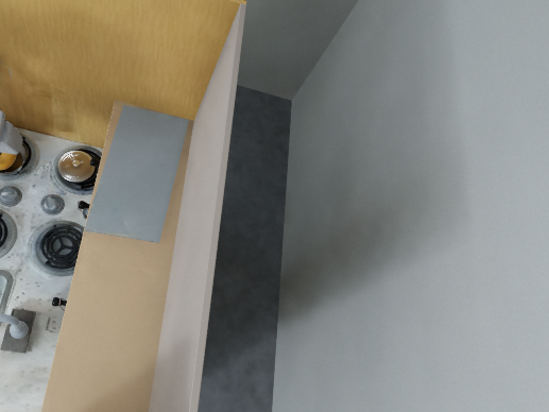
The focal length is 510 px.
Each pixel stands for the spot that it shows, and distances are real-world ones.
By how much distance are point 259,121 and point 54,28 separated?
1.491 m

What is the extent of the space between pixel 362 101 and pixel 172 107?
80.0 cm

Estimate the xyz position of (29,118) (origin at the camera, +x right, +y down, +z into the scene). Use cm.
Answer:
(-55.9, -20.0, 115.6)

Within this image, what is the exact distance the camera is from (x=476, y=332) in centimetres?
97.0

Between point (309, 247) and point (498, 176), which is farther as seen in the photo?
point (309, 247)

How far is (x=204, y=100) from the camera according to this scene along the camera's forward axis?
3.329 ft

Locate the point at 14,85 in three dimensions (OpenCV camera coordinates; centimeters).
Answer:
(-53.9, -25.0, 105.1)

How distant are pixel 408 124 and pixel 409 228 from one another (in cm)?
29.6

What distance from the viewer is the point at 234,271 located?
2018 millimetres

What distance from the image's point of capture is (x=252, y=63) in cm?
225.4

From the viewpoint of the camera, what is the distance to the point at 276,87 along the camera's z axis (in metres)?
2.391

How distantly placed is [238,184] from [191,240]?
1397 mm

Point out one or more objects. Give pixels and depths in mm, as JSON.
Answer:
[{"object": "silver pot cover", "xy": [76, 167], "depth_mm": 1179}]

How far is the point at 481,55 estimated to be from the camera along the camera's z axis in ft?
3.765

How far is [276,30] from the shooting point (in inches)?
81.69

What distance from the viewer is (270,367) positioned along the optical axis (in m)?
1.915

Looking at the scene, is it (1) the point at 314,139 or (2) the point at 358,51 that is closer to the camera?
(2) the point at 358,51

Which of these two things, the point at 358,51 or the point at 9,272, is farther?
the point at 358,51
